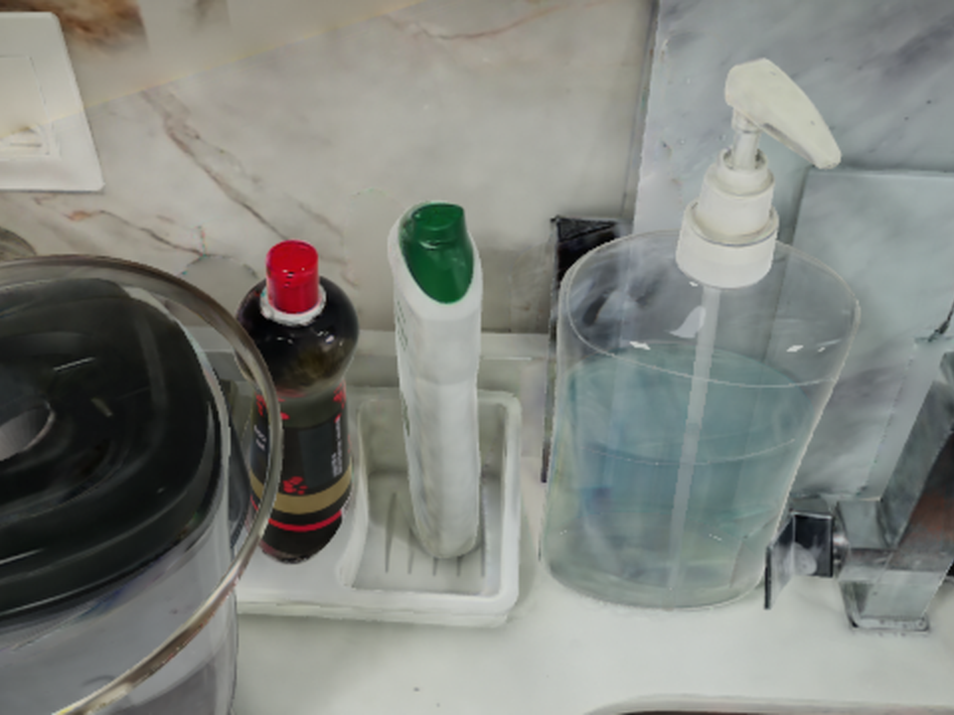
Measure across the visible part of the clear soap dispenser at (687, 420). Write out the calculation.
Actual size ≈ 13.9 cm
Opposite edges: (554, 409), (812, 432)
Size in the image = √((812 − 554)² + (432 − 409)²) = 259 px
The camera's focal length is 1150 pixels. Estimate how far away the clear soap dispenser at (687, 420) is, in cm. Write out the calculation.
Distance = focal length × actual size / size in the image = 1150 × 13.9 / 259 = 61.7 cm
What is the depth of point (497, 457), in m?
0.808
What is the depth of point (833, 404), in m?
0.719
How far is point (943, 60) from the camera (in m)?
0.586
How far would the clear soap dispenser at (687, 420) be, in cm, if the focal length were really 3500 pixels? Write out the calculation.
Distance = focal length × actual size / size in the image = 3500 × 13.9 / 259 = 187.8 cm
